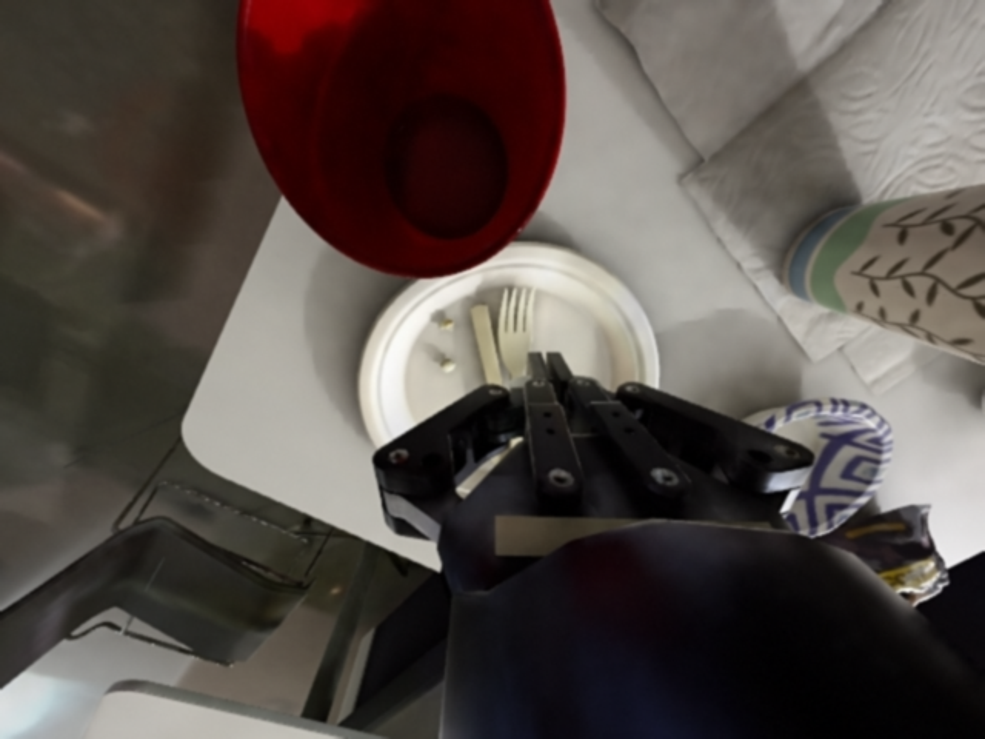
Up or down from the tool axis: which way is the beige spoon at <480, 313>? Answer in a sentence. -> To aim directly at the beige spoon at <480, 313>, the end effector must shift, in its own frame, up.
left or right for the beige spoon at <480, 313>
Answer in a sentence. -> In this image, the beige spoon at <480, 313> sits on the gripper's left.
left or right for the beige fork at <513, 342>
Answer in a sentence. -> In this image, the beige fork at <513, 342> sits on the gripper's left.
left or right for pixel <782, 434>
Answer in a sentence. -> In this image, pixel <782, 434> sits on the gripper's right.
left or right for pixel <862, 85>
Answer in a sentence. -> In this image, pixel <862, 85> sits on the gripper's right.
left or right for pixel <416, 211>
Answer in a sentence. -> In this image, pixel <416, 211> sits on the gripper's left.
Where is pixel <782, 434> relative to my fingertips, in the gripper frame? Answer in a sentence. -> The TCP reaches pixel <782, 434> after a tool-frame translation of 9.0 inches to the right, 3.7 inches down and 2.4 inches forward.
